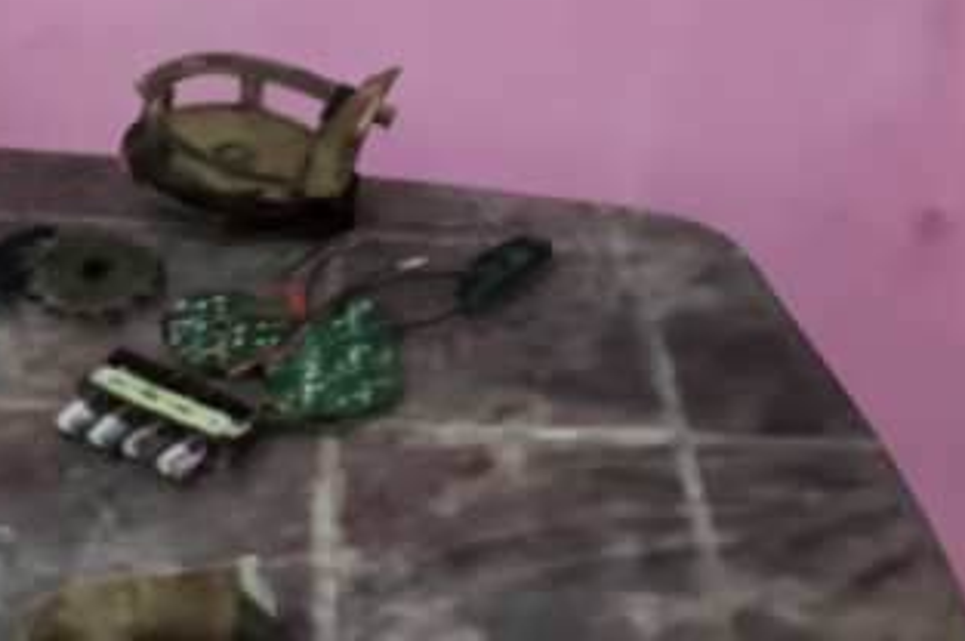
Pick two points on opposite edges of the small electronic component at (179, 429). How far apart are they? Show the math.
True span ≈ 7.8 cm
Endpoints: (77, 386), (243, 457)
Span in pixels = √((243 − 77)² + (457 − 386)²) = 181 px
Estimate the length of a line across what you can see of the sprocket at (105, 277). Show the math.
True span ≈ 5.9 cm
Endpoints: (34, 270), (165, 283)
Span in pixels = √((165 − 34)² + (283 − 270)²) = 132 px
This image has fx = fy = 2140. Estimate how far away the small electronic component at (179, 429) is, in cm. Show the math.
Distance from the camera = focal length × true span ÷ span in pixels = 2140 × 7.8 ÷ 181 = 92.2 cm
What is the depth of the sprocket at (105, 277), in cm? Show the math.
Distance from the camera = focal length × true span ÷ span in pixels = 2140 × 5.9 ÷ 132 = 95.7 cm
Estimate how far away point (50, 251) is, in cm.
95.2
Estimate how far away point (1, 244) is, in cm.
95.5
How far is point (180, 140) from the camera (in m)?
0.99
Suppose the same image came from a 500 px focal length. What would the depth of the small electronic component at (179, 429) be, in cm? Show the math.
Distance from the camera = focal length × true span ÷ span in pixels = 500 × 7.8 ÷ 181 = 21.5 cm
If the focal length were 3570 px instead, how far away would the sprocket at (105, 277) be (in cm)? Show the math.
Distance from the camera = focal length × true span ÷ span in pixels = 3570 × 5.9 ÷ 132 = 159.6 cm
